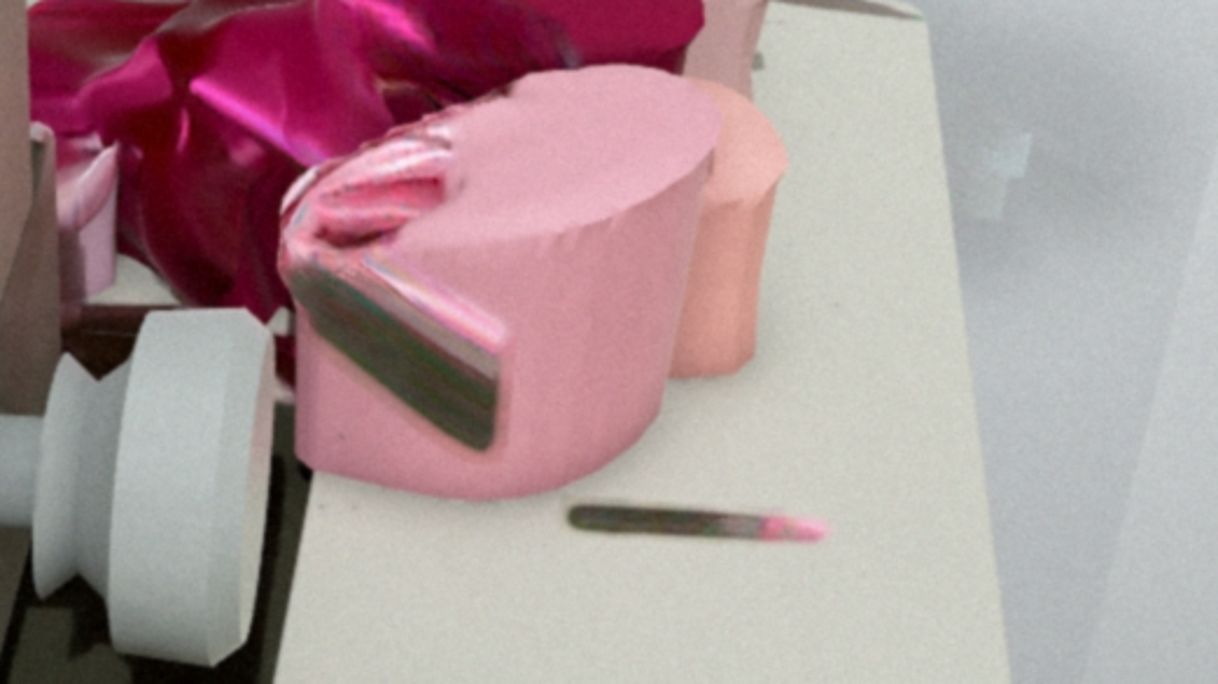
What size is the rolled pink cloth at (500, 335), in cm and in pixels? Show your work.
Actual span ≈ 10.2 cm
Edge pixels: (500, 89), (500, 499)
Span in pixels = 499 - 89 = 410 px
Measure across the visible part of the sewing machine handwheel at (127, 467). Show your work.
Actual span ≈ 6.1 cm
Edge pixels: (112, 634), (139, 334)
Span in pixels = √((139 - 112)² + (634 - 334)²) = 301 px
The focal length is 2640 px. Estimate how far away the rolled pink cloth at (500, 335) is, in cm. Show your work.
Depth = focal length · actual span / span in pixels = 2640 · 10.2 / 410 = 65.7 cm
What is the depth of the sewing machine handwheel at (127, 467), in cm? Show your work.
Depth = focal length · actual span / span in pixels = 2640 · 6.1 / 301 = 53.5 cm
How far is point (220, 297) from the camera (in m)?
0.70
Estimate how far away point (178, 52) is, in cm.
70.5
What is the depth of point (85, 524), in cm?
54.3
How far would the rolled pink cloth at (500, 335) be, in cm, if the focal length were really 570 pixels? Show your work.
Depth = focal length · actual span / span in pixels = 570 · 10.2 / 410 = 14.2 cm
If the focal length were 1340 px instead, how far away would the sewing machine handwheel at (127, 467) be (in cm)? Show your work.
Depth = focal length · actual span / span in pixels = 1340 · 6.1 / 301 = 27.2 cm
